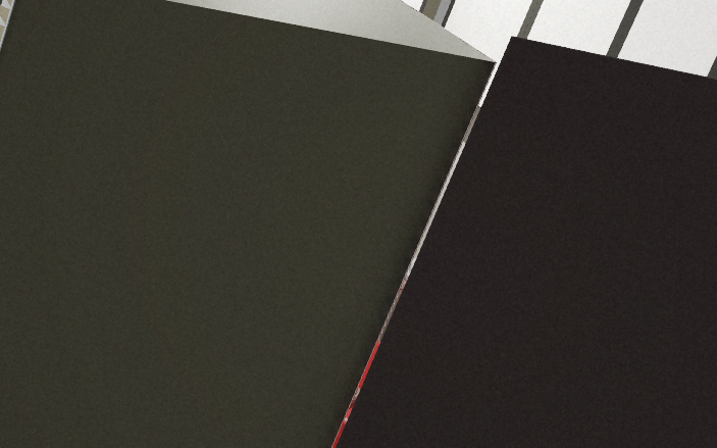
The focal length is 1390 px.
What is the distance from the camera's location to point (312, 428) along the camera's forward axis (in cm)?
334.0

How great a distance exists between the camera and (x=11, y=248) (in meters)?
2.567

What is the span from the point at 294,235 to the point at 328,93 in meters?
0.333

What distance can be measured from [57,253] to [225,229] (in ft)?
1.215

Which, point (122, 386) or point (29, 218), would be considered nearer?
point (29, 218)

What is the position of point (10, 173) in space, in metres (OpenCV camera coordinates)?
(-0.617, -0.089, 2.485)

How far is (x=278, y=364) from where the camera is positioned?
10.353ft

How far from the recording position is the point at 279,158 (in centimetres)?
284.3

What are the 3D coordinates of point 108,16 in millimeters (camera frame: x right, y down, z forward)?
(-436, -361, 2440)

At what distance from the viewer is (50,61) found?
2418 mm

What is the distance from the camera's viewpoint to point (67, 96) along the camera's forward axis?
2473 millimetres

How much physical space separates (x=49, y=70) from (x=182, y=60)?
10.31 inches

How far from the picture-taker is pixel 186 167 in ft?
8.895

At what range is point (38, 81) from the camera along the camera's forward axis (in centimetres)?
242.3

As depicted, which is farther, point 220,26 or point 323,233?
point 323,233

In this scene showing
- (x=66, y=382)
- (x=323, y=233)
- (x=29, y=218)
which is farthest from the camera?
(x=323, y=233)

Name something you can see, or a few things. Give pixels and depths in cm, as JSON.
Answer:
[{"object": "cabinet", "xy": [98, 249], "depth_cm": 268.6}]

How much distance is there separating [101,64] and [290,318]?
84.8cm
